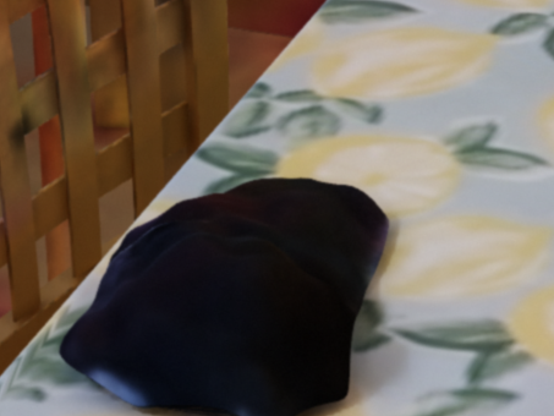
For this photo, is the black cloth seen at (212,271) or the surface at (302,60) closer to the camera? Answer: the black cloth seen at (212,271)
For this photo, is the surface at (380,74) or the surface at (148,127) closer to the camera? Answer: the surface at (380,74)
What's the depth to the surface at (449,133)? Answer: ~1.35 m
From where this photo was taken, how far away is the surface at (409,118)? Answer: ~1.36 m
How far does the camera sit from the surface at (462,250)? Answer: ~1.26 m
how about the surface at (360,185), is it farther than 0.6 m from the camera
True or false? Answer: true
